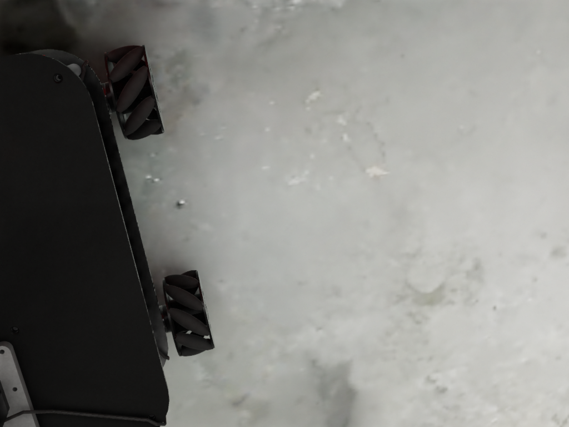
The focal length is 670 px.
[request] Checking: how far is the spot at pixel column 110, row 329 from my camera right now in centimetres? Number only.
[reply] 96.2
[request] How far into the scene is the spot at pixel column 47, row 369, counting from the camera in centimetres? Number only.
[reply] 96.1
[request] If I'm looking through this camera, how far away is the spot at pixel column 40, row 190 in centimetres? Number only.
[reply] 89.3
